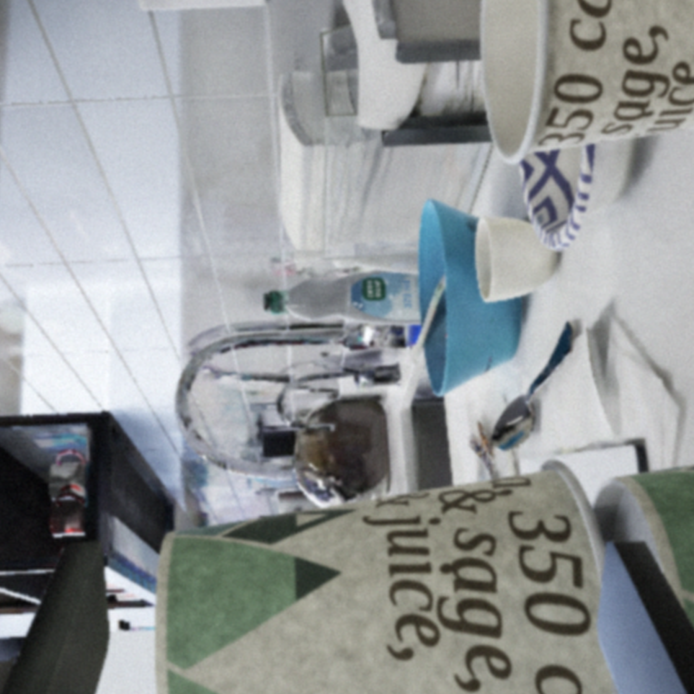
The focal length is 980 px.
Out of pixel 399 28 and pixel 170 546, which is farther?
pixel 399 28

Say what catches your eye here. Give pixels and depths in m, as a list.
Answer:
- coffee cup (315, 605): 0.250 m
- folded paper towels (293, 173): 0.960 m
- dish soap bottle (356, 296): 1.264 m
- small white cup (502, 250): 0.688 m
- square napkin (395, 82): 0.711 m

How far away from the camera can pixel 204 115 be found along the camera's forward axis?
105.0 centimetres

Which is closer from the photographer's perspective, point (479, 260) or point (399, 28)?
point (399, 28)

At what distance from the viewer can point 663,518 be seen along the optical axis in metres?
0.220

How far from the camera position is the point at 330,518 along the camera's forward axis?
0.890 ft

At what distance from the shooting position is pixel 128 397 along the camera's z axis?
2055 millimetres

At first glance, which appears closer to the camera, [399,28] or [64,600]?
[64,600]

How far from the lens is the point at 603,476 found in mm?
603

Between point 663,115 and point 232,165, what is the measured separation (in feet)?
2.920

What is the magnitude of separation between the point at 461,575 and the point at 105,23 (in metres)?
0.775

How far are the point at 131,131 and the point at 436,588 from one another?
91.2cm

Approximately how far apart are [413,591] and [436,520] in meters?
0.022

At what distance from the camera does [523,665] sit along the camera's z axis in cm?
24.4

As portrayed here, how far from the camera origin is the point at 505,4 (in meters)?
0.360

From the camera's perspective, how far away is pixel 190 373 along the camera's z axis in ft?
5.142

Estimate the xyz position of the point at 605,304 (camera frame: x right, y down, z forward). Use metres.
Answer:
(0.157, -0.026, 0.605)

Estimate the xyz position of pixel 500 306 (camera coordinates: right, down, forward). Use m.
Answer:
(0.125, -0.034, 0.808)
